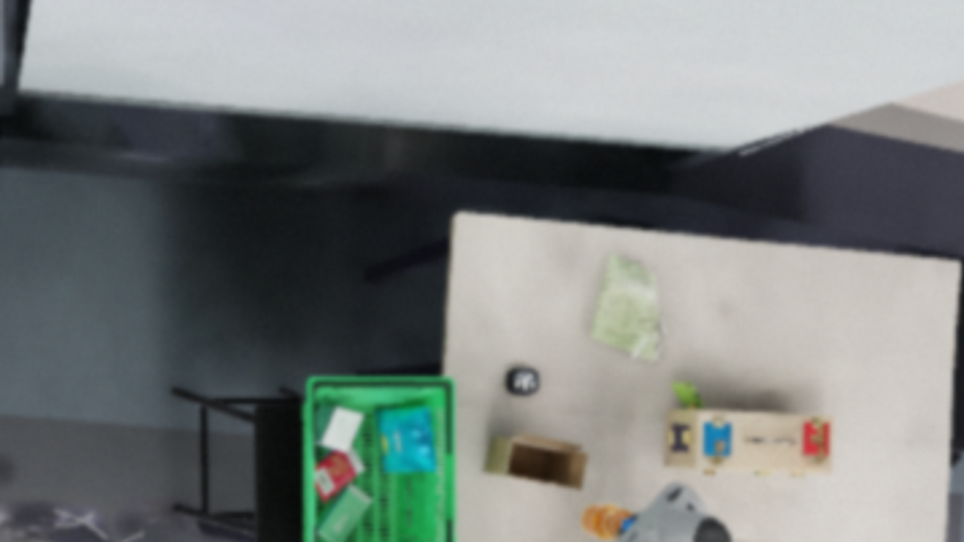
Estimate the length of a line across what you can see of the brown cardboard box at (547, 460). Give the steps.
True size ≈ 19.4 cm
Opposite edges: (487, 449), (584, 468)
Size in the image = √((584 - 487)² + (468 - 449)²) = 99 px
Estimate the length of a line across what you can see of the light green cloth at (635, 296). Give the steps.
True size ≈ 16.8 cm
Opposite edges: (623, 349), (643, 268)
Size in the image = √((643 - 623)² + (349 - 268)²) = 83 px
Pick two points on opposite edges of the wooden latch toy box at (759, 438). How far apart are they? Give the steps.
True size ≈ 34.2 cm
Opposite edges: (666, 422), (831, 452)
Size in the image = √((831 - 666)² + (452 - 422)²) = 168 px
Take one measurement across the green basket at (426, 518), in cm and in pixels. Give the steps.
True size ≈ 28.7 cm
Opposite edges: (303, 490), (454, 490)
Size in the image = 454 - 303 = 151 px
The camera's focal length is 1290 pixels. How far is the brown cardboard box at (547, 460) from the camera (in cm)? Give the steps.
Distance from the camera = focal length × true size / size in the image = 1290 × 19.4 / 99 = 252.8 cm
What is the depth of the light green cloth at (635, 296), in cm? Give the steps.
Distance from the camera = focal length × true size / size in the image = 1290 × 16.8 / 83 = 261.1 cm
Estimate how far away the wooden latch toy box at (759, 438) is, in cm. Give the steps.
Distance from the camera = focal length × true size / size in the image = 1290 × 34.2 / 168 = 262.6 cm
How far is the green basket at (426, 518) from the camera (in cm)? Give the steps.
Distance from the camera = focal length × true size / size in the image = 1290 × 28.7 / 151 = 245.2 cm
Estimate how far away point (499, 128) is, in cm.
264.6
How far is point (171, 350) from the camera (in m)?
3.08
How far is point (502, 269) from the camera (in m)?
2.54
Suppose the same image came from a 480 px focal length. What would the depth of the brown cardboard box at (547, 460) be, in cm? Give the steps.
Distance from the camera = focal length × true size / size in the image = 480 × 19.4 / 99 = 94.1 cm
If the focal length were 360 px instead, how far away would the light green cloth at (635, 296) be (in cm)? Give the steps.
Distance from the camera = focal length × true size / size in the image = 360 × 16.8 / 83 = 72.9 cm
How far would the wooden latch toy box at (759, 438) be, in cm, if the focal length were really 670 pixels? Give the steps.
Distance from the camera = focal length × true size / size in the image = 670 × 34.2 / 168 = 136.4 cm
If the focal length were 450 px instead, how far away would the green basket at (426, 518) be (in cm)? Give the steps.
Distance from the camera = focal length × true size / size in the image = 450 × 28.7 / 151 = 85.5 cm
